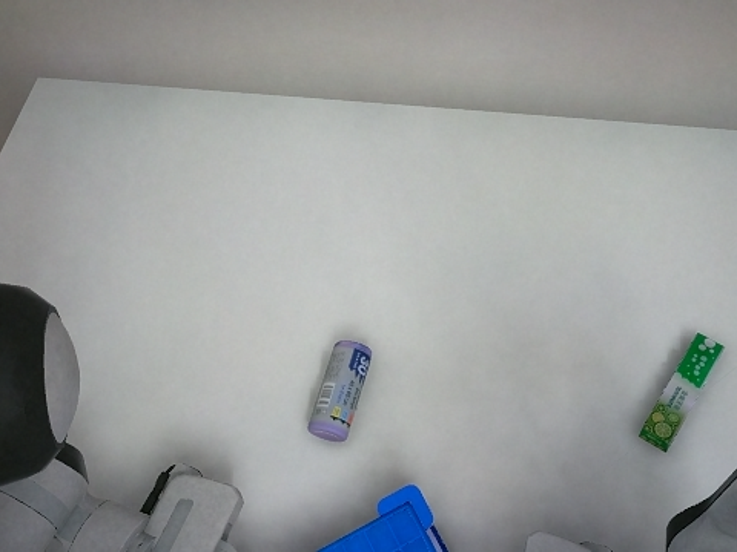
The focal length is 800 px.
**Question:** Looking from the camera, how much further away is the long box @ (x=690, y=368) than the point at (x=0, y=456)?
**Answer:** 52.3 cm.

**Question:** how much behind the point at (x=485, y=377) is the point at (x=123, y=186)
**Answer:** 19.9 cm.

**Question:** Estimate the camera's range to the purple cylinder @ (x=340, y=408).
**Answer:** 90.1 cm.

**Question:** Determine whether the point at (x=570, y=100) or the point at (x=366, y=460) is closer to the camera.
**Answer:** The point at (x=366, y=460).

